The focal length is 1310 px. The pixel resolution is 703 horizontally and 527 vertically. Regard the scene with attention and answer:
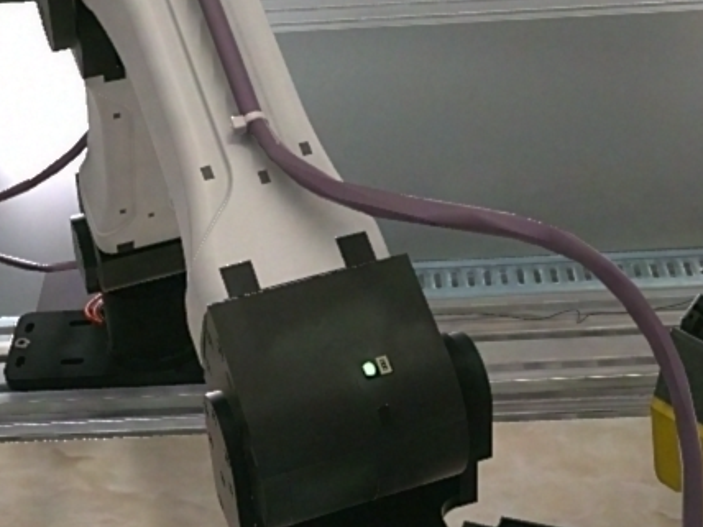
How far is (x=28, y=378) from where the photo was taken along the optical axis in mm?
852

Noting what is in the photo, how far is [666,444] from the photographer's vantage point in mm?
591

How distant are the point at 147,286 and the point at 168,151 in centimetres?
39.3

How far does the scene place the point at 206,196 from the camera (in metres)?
0.41

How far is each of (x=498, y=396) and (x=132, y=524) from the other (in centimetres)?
25.6

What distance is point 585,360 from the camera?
34.07 inches

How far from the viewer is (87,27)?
21.40 inches

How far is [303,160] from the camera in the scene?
408 millimetres

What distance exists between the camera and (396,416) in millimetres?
388

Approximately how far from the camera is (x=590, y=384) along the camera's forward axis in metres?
0.85

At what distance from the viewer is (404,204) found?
384 millimetres

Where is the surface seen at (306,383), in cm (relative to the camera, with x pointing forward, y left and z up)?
(38.5, 1.3, -3.5)

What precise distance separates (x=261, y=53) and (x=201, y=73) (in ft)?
0.08

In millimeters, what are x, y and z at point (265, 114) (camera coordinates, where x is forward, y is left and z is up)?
(429, 28, 49)

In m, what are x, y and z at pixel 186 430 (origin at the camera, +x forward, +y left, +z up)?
(0.859, 0.109, -0.110)
